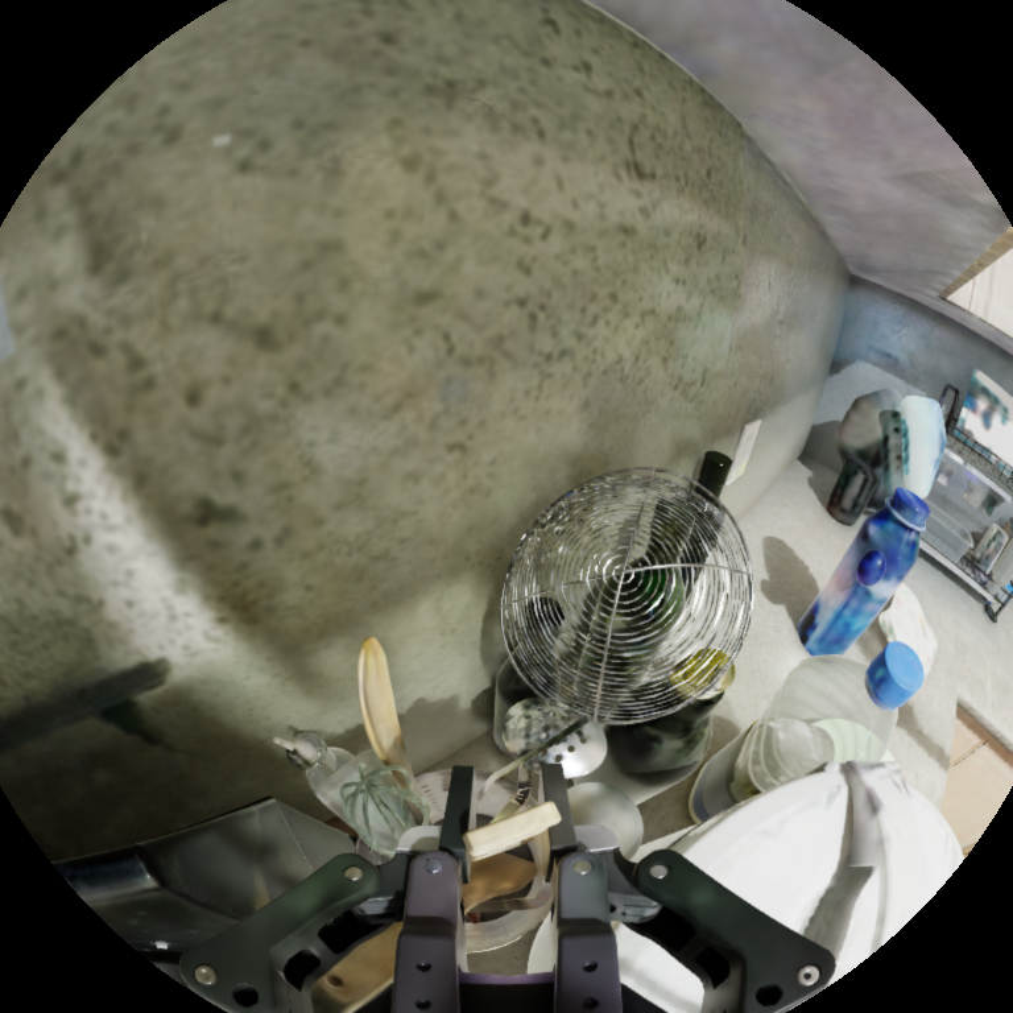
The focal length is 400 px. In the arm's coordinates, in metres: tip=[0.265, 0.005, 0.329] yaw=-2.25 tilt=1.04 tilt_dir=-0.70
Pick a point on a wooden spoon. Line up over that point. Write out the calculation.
Wooden spoon: pixel (385, 715)
Spot straight below the gripper: (496, 847)
Gap right in the image ≈ -0.066 m
Gap up in the image ≈ 0.053 m
Image right, in the arm's axes = (cos(yaw), sin(yaw)) = (cos(-2.25), sin(-2.25)) = (-0.628, -0.778)
Image up, in the arm's axes = (-sin(yaw), cos(yaw)) = (0.778, -0.628)
Move = gap right · image right + gap up · image up = -0.066 · (-0.628, -0.778) + 0.053 · (0.778, -0.628) = (0.083, 0.018) m
Target = tip + move = (0.265, 0.005) + (0.083, 0.018) = (0.348, 0.023) m
Length of the move = √(0.083² + 0.018²) = 0.085 m
Lined up before moving (within 0.02 m)? 0.085 ≥ 0.02, so no
